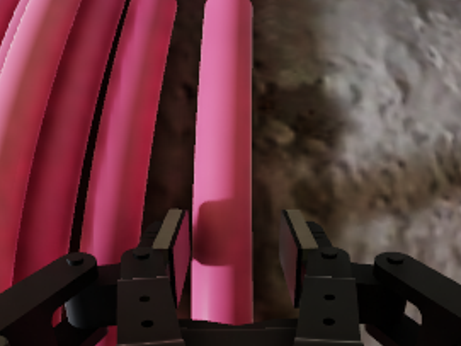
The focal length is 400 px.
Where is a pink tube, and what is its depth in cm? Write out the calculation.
Location: (216, 104)
Opposite edges: (195, 144), (251, 144)
Size in the image = 251 − 195 = 56 px
True size ≈ 2.4 cm
Distance = focal length × true size ÷ size in the image = 400 × 2.4 ÷ 56 = 17.1 cm
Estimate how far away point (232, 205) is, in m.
0.154
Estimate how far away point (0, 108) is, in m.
0.134
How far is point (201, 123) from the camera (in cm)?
16.9
